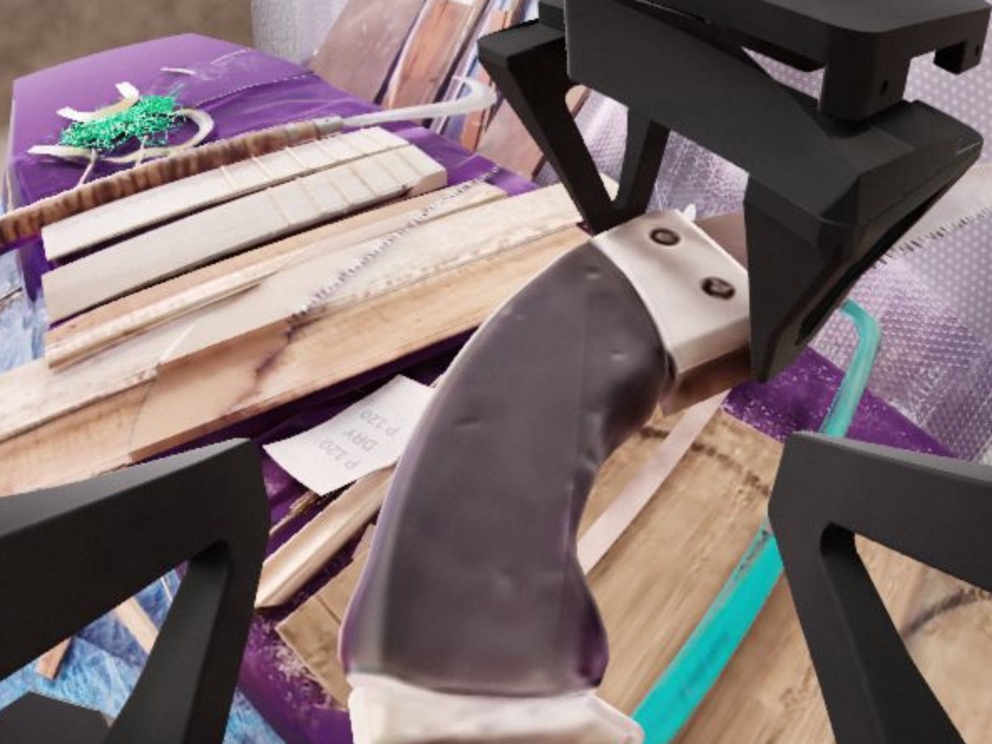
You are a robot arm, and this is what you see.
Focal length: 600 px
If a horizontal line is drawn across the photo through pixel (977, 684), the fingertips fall above it.
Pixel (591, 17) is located 8.4 centimeters from the end effector's fingertips.
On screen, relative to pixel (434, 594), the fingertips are higher.
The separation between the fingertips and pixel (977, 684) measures 29.4 centimeters.
